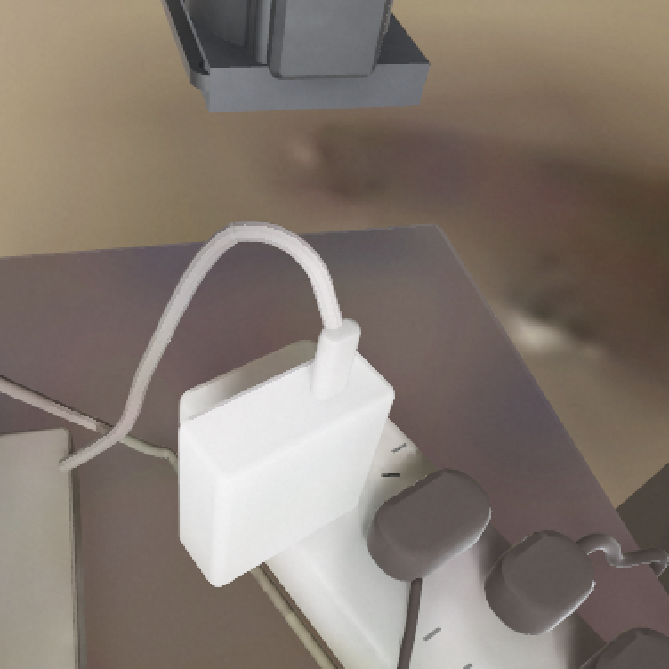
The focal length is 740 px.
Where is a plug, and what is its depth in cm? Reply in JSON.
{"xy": [527, 605], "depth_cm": 20.1}
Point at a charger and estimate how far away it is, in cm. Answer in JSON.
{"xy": [330, 410], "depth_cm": 18.5}
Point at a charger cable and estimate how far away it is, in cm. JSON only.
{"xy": [296, 249], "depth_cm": 15.5}
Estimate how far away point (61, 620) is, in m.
0.206
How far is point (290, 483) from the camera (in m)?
0.189
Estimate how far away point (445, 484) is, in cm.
22.3
